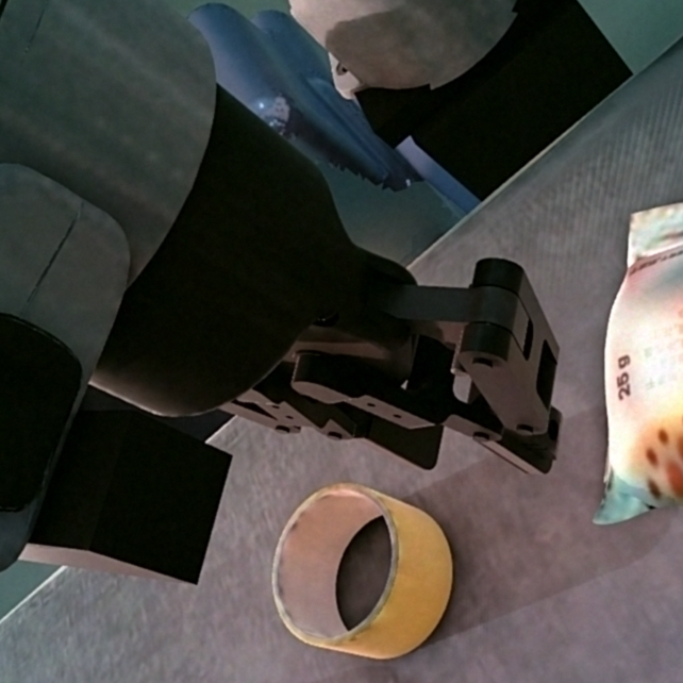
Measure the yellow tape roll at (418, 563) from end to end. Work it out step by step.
Actual span ≈ 9.8 cm
Edge pixels: (276, 550), (449, 593)
Span in pixels = √((449 − 276)² + (593 − 550)²) = 178 px
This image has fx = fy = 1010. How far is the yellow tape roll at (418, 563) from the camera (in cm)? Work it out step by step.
Depth = focal length × actual span / span in pixels = 1010 × 9.8 / 178 = 55.6 cm
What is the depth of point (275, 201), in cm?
21.8
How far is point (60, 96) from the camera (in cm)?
17.1
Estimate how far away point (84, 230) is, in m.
0.177
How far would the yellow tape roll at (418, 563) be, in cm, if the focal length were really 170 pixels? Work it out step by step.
Depth = focal length × actual span / span in pixels = 170 × 9.8 / 178 = 9.4 cm
